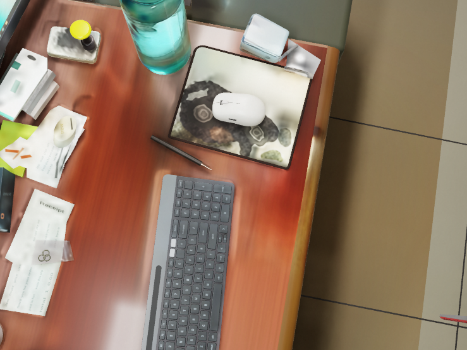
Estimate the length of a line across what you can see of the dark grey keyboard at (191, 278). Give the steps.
Real size ~ 13.6 cm
Edges: (150, 274), (225, 282)
Size in the image = sqrt((225 - 150)**2 + (282 - 274)**2) = 75 px
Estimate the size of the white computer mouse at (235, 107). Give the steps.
Real size ~ 10.3 cm
Edges: (213, 103), (265, 113)
Size in the image = sqrt((265 - 213)**2 + (113 - 103)**2) = 53 px
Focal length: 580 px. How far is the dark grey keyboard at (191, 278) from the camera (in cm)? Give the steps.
Distance = focal length * real size / size in the image = 580 * 13.6 / 75 = 105.2 cm
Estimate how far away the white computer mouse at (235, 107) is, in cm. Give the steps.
Distance = focal length * real size / size in the image = 580 * 10.3 / 53 = 112.7 cm
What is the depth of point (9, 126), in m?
1.11
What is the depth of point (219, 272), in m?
1.06
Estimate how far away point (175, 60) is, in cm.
110.8
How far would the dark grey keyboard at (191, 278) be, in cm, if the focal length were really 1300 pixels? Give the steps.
Distance = focal length * real size / size in the image = 1300 * 13.6 / 75 = 235.7 cm
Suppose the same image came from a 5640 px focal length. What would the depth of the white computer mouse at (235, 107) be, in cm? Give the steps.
Distance = focal length * real size / size in the image = 5640 * 10.3 / 53 = 1096.1 cm
